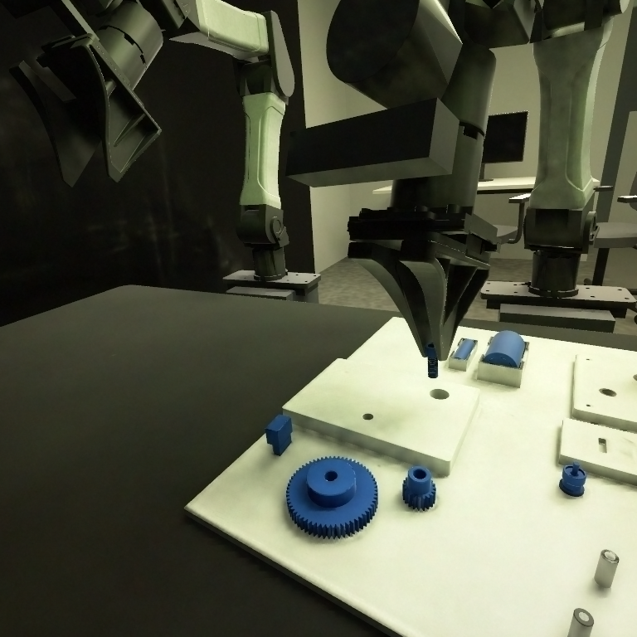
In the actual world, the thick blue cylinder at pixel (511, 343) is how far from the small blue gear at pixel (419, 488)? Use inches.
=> 8.3
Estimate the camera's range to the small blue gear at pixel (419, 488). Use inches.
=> 9.9
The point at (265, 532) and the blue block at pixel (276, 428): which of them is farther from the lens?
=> blue block at pixel (276, 428)
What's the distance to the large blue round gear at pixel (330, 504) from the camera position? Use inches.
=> 9.8
